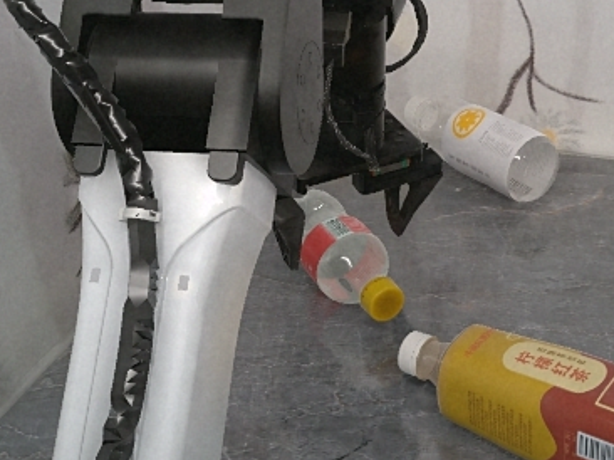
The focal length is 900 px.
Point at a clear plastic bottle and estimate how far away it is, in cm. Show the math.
Pixel: (326, 245)
Edge pixels: (307, 270), (357, 220)
Span in pixels = √((357 - 307)² + (270 - 220)²) = 71 px
True span ≈ 5.8 cm
Distance from the camera = focal length × true span / span in pixels = 900 × 5.8 / 71 = 73.5 cm
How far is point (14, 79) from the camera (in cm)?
68.1
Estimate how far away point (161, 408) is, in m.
0.304
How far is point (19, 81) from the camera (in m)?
0.686
